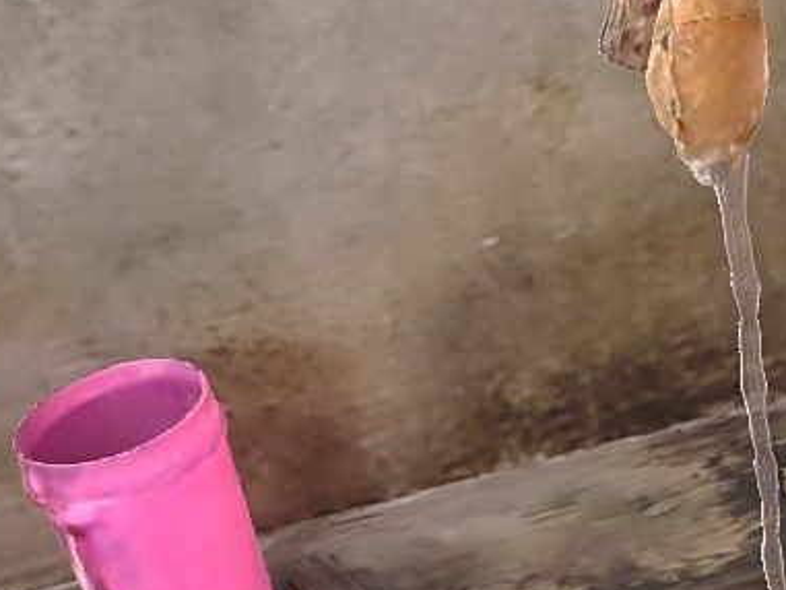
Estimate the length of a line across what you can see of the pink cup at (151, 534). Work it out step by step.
Actual span ~ 8.1 cm
Edge pixels: (74, 573), (241, 490)
Apparent span = sqrt((241 - 74)**2 + (573 - 490)**2) = 186 px
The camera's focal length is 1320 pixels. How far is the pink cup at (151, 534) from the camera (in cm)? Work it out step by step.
Depth = focal length * actual span / apparent span = 1320 * 8.1 / 186 = 57.5 cm
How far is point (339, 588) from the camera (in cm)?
67.4
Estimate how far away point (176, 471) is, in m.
0.566
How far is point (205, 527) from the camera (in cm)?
58.7
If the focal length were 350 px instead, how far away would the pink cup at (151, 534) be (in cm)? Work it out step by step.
Depth = focal length * actual span / apparent span = 350 * 8.1 / 186 = 15.2 cm
